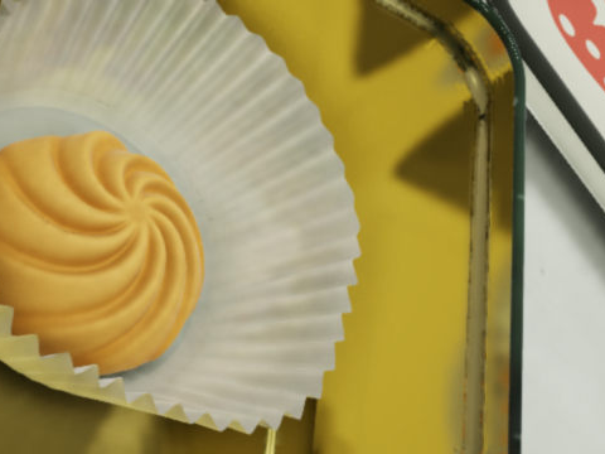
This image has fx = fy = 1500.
Looking at this photo, what's the depth of pixel x=178, y=378?
Answer:
25.3 cm.
How far is pixel x=11, y=414 from where the picture was taken?
Answer:
23.8 cm.
Which object has the greater depth, pixel x=345, y=187 or pixel x=595, y=356?
Answer:
Pixel x=595, y=356.
Can you tell if pixel x=222, y=360 is more than 10 cm away from the camera? Reply YES or NO.
Answer:
YES.
From the camera, how far is pixel x=127, y=231?
Answer:
23.7 cm.
At what distance from the camera does pixel x=115, y=399 appear?
Answer:
21.8 cm.
